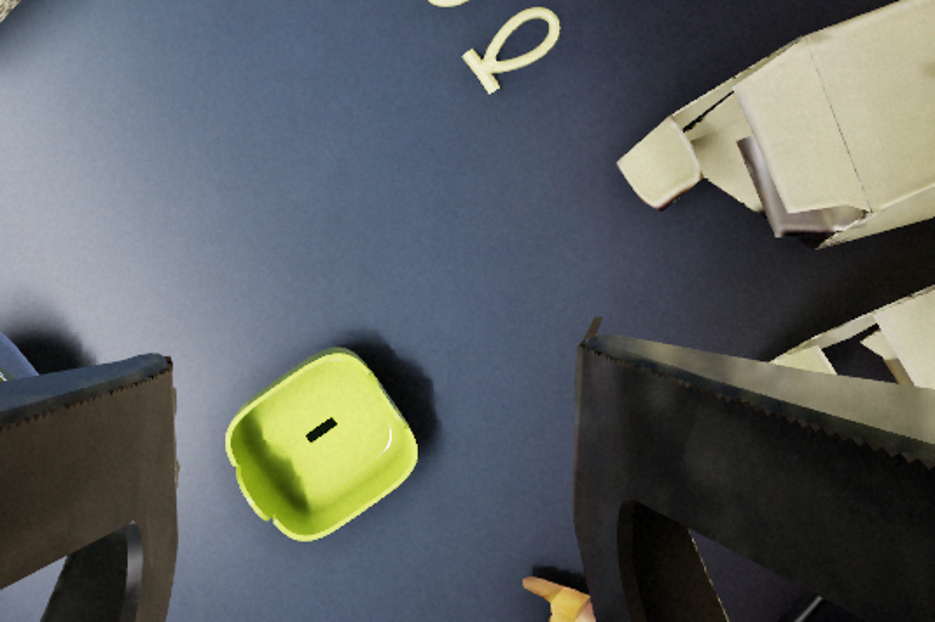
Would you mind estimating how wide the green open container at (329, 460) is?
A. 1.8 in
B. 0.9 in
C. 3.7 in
A.
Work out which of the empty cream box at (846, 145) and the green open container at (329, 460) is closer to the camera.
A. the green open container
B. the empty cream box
B.
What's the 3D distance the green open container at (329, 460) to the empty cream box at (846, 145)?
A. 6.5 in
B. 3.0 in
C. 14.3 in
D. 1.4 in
A.
